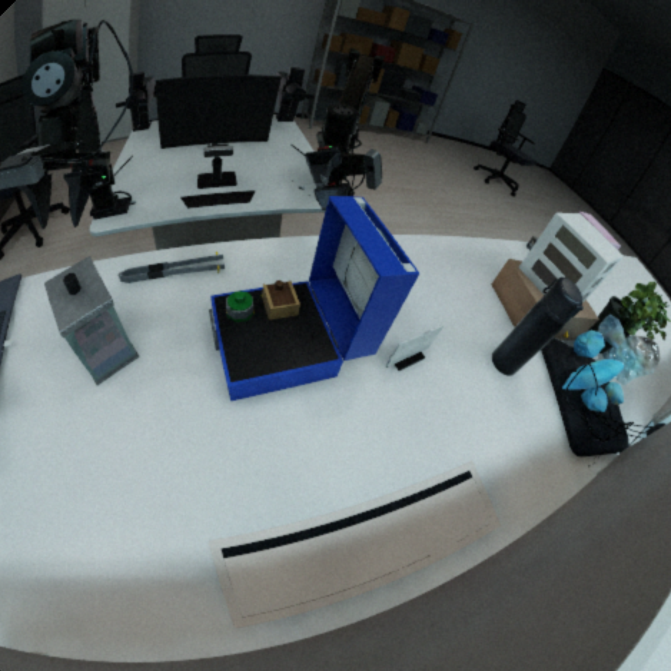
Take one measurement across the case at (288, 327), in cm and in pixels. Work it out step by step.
Actual span ≈ 29.1 cm
Endpoints: (226, 381), (394, 239)
Span in pixels = √((394 - 226)² + (381 - 239)²) = 220 px
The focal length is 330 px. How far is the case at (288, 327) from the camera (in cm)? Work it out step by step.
Depth = focal length · actual span / span in pixels = 330 · 29.1 / 220 = 43.6 cm
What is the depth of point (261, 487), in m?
0.39
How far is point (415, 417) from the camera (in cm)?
50.4
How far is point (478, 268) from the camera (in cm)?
79.7
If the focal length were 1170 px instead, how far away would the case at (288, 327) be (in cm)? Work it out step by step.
Depth = focal length · actual span / span in pixels = 1170 · 29.1 / 220 = 154.8 cm
